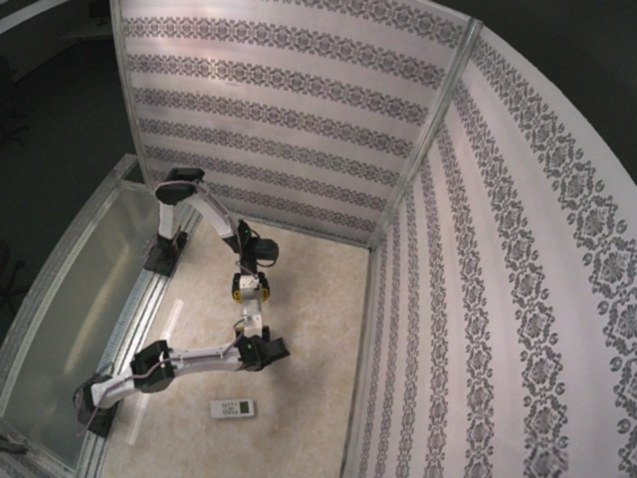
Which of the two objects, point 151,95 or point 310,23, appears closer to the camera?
point 310,23

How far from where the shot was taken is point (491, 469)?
0.942 feet

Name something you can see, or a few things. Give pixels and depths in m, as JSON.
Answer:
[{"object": "white remote control", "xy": [241, 410], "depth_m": 0.818}]

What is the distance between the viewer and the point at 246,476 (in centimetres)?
71.0

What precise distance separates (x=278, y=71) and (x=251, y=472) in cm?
116.4

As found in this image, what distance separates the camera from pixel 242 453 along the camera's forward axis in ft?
2.465

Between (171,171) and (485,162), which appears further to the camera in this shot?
(171,171)

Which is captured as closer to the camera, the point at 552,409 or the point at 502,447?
the point at 552,409

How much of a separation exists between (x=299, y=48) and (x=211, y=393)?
1035mm

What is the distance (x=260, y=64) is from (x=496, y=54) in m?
0.631

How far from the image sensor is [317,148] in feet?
3.366

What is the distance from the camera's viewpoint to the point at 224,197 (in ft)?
4.230

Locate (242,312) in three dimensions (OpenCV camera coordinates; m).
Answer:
(-0.258, 0.248, 1.031)

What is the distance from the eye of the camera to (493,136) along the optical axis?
1.686ft

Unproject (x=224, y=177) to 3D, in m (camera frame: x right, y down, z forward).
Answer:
(-0.374, -0.243, 1.200)

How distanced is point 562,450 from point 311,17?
960 mm

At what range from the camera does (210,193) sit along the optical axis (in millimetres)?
826

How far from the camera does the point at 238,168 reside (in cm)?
115.3
